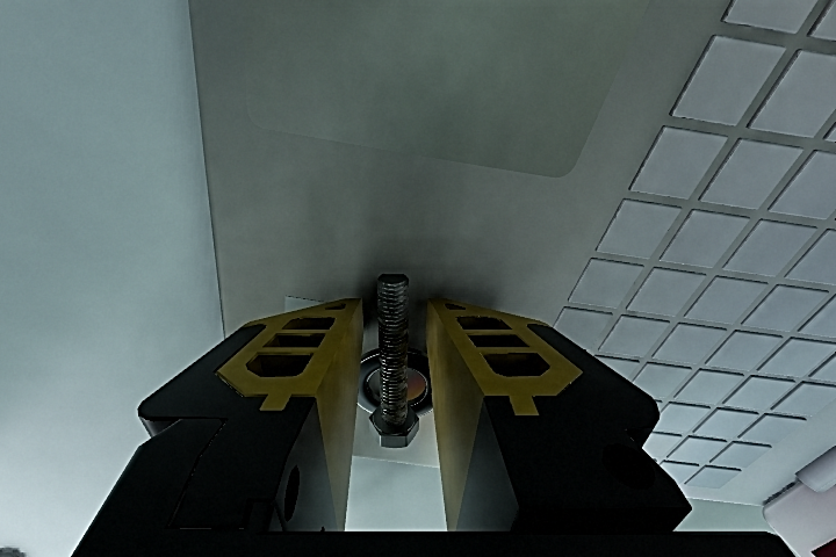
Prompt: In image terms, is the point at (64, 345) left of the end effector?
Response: Yes

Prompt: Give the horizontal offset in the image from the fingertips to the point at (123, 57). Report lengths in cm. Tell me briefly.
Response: Best guess: 6.9 centimeters left.

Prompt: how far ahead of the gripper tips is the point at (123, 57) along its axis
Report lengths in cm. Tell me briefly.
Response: Still 1.5 centimeters.

